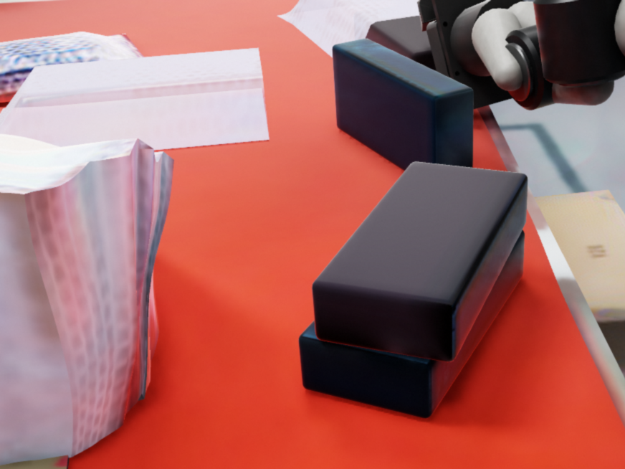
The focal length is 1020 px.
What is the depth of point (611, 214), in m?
1.745
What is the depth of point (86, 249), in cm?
44.2
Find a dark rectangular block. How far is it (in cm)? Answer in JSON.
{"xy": [429, 120], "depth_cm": 70.6}
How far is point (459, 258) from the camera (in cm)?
50.0
